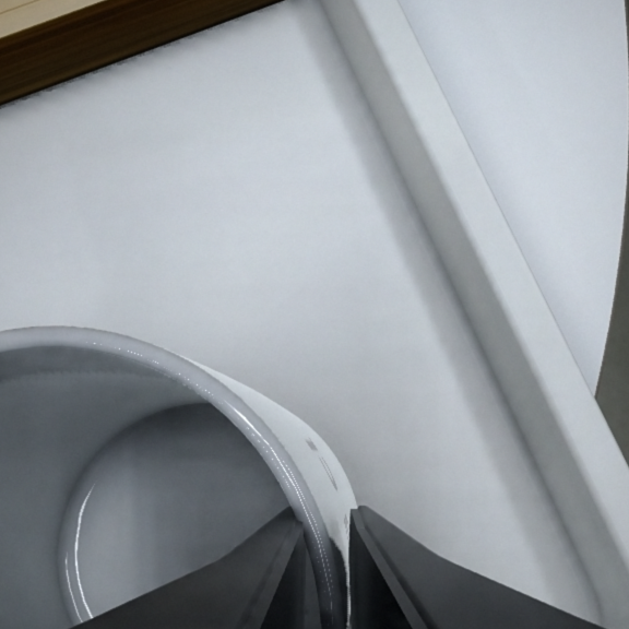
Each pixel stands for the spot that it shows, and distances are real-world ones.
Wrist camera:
Tell me how far it is between the spot at (197, 143) and the spot at (69, 306).
Answer:
6.4 cm.
Compare the depth of the spot at (197, 143) and the spot at (315, 514); which is closer to the camera?
Answer:
The spot at (315, 514).
What's the length of the vector from the spot at (486, 493) to the spot at (152, 218)?
Answer:
12.9 cm.
Could you check if the spot at (116, 276) is closer to the camera than 13 cm?
Answer:
No.
